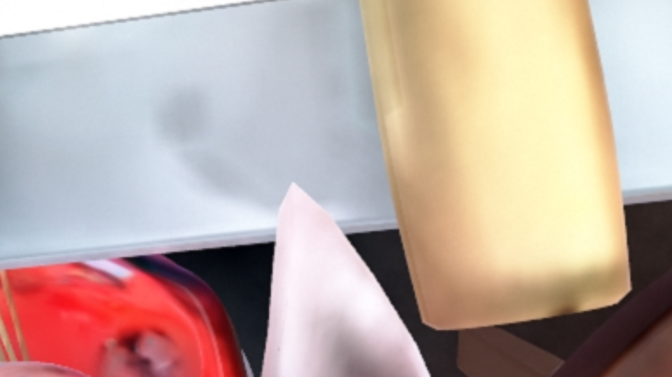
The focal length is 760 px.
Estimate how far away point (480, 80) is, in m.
0.10
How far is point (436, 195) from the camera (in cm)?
10.4
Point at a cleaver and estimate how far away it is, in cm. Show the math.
Pixel: (461, 160)
Endpoints: (384, 159), (612, 123)
Size in pixels = √((612 − 384)² + (159 − 123)²) = 231 px
True size ≈ 3.1 cm
Depth = focal length × true size / size in pixels = 760 × 3.1 / 231 = 10.2 cm
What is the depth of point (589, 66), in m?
0.10
